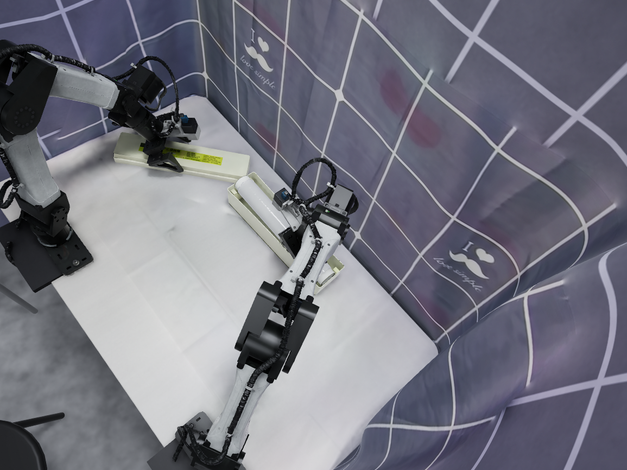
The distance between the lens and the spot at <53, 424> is 1.47 m.
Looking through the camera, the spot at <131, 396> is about 0.88 m away.
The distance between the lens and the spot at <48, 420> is 1.36 m.
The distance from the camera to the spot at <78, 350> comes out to 1.59 m.
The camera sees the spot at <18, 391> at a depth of 1.50 m.
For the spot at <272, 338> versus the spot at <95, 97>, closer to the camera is the spot at <272, 338>.
